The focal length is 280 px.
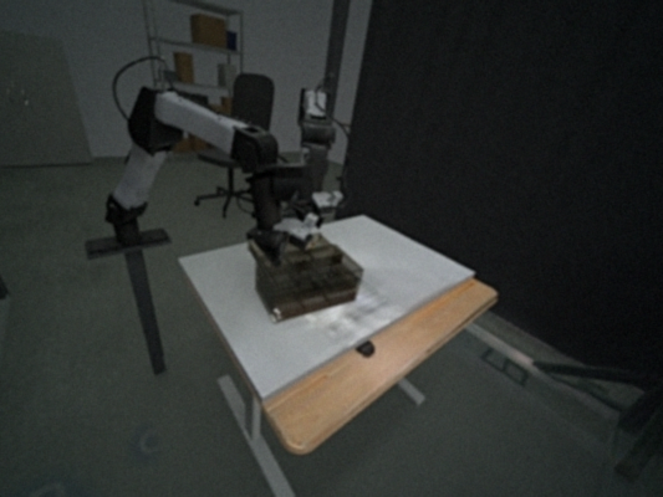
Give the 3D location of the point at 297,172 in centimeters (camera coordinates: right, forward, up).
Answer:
(-6.5, 49.5, 13.9)

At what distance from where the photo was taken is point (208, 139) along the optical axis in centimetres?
51.4

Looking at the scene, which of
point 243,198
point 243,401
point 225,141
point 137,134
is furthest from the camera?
point 243,198

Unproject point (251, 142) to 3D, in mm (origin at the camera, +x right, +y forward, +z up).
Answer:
(-145, 481, 190)

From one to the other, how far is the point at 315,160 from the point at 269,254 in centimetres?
23.6

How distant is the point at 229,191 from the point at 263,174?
217.9 centimetres

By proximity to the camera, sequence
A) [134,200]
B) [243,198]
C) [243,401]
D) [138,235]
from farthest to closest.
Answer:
[243,198] → [243,401] → [138,235] → [134,200]

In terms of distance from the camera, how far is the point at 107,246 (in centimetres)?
70.6

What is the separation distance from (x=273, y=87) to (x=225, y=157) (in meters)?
0.693

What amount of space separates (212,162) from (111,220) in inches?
66.32

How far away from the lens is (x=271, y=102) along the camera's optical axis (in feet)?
7.495

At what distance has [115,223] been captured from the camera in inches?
26.87

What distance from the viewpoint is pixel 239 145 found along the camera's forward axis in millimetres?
484

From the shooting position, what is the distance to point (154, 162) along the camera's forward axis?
60.1cm

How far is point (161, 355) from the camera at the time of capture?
99.5 cm

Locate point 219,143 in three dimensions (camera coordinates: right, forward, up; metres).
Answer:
(-0.215, 0.505, 0.200)

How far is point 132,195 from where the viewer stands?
0.644 metres

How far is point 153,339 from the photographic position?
0.941 metres

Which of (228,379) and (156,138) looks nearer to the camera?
(156,138)

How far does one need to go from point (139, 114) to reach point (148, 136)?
0.130ft

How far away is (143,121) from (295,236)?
0.379 m

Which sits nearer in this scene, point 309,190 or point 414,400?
point 309,190

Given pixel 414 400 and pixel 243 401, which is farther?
pixel 414 400
